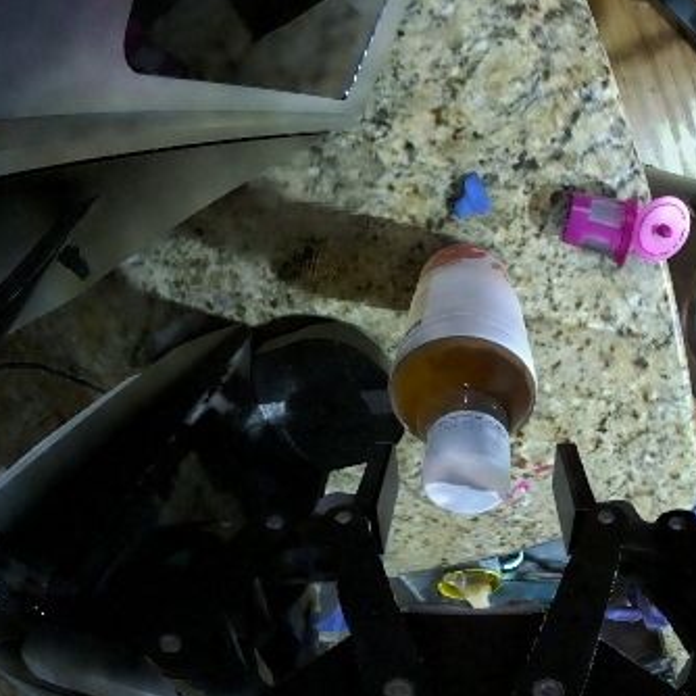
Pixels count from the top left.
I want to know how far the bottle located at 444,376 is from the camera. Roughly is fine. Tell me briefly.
Its depth is about 17 cm.
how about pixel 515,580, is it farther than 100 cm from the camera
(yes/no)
no
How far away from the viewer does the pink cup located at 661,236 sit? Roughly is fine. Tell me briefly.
Somewhere near 26 cm.
